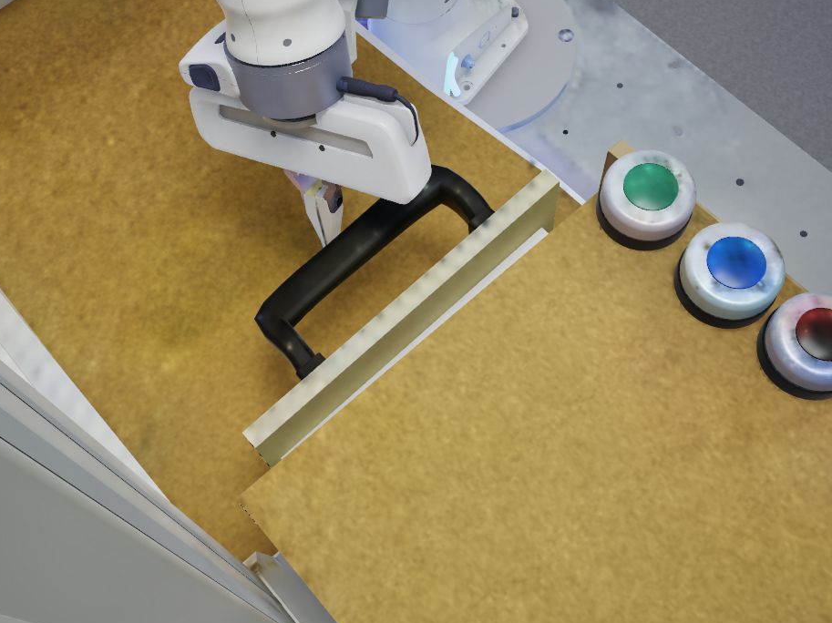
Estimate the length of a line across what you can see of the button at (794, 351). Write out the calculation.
Physical size ≈ 7.0 cm
Edges: (794, 296), (794, 396)
Size in pixels = 396 − 296 = 100 px
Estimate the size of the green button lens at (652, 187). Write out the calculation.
Physical size ≈ 3.9 cm
Edges: (623, 187), (677, 187)
Size in pixels = 677 − 623 = 54 px
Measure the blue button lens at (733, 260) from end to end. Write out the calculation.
Physical size ≈ 3.9 cm
Edges: (712, 246), (760, 279)
Size in pixels = √((760 − 712)² + (279 − 246)²) = 58 px
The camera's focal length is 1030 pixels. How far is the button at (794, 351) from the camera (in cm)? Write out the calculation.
Depth = focal length × physical size / size in pixels = 1030 × 7.0 / 100 = 72.1 cm
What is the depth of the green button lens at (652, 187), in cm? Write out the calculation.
Depth = focal length × physical size / size in pixels = 1030 × 3.9 / 54 = 74.4 cm
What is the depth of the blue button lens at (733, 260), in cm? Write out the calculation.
Depth = focal length × physical size / size in pixels = 1030 × 3.9 / 58 = 69.3 cm
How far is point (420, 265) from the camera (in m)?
1.03
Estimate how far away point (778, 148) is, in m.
1.27
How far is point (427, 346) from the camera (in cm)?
75.7
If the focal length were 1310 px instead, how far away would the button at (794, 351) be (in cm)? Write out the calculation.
Depth = focal length × physical size / size in pixels = 1310 × 7.0 / 100 = 91.7 cm
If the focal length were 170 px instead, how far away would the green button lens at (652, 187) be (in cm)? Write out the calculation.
Depth = focal length × physical size / size in pixels = 170 × 3.9 / 54 = 12.3 cm
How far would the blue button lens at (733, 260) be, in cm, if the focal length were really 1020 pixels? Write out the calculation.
Depth = focal length × physical size / size in pixels = 1020 × 3.9 / 58 = 68.6 cm
